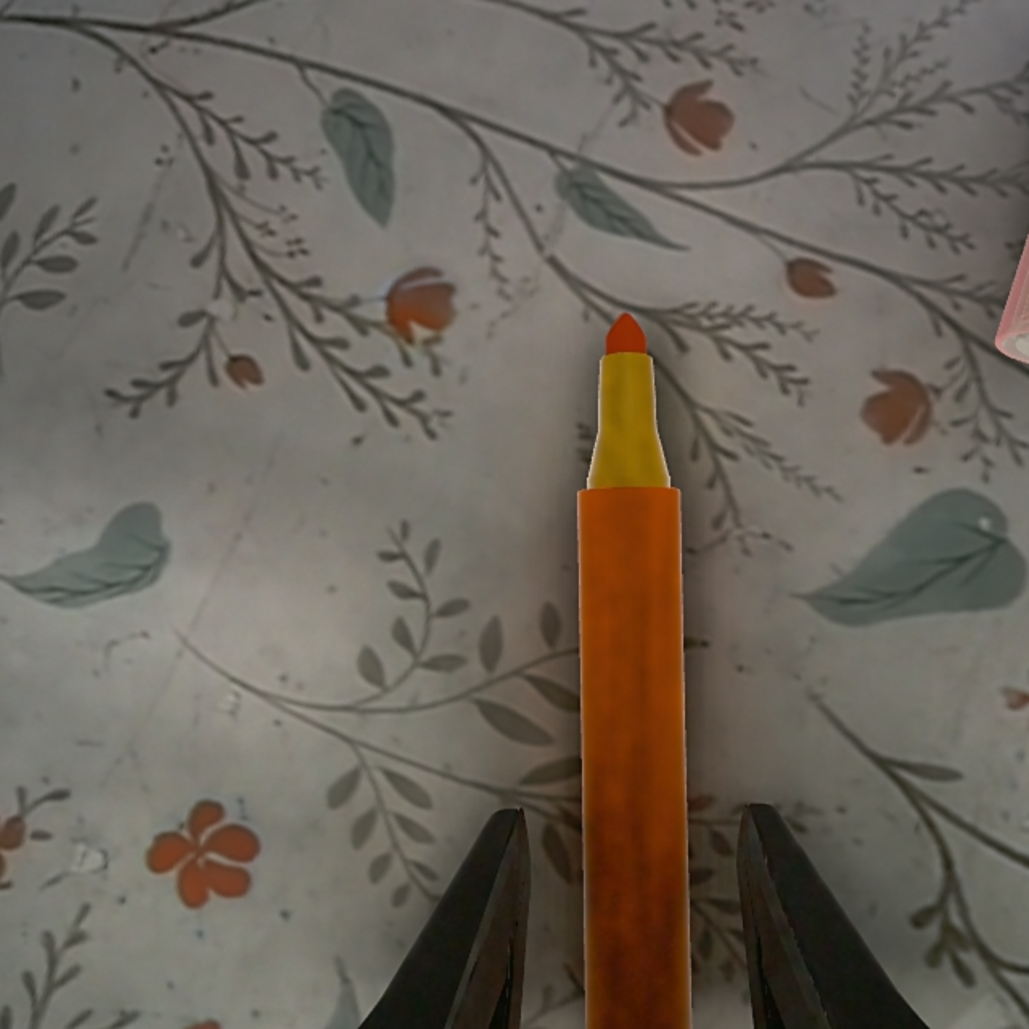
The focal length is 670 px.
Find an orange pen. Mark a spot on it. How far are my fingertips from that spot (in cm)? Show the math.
Where the fingertips would meet: pixel (634, 849), depth ≈ 9.5 cm
Orange pen: pixel (648, 563), depth ≈ 9.0 cm
Forward = object depth − fingertip depth = 9.0 − 9.5 = -0.5 cm
Right of the fingertips ≈ 0.2 cm
Down from the fingertips ≈ -4.1 cm
Total distance = √(forward² + right² + down²) = √((-0.5)² + 0.2² + (-4.1)²) = 4.1 cm
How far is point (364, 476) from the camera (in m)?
0.108
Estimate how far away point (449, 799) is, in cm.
10.6
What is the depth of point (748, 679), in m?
0.105
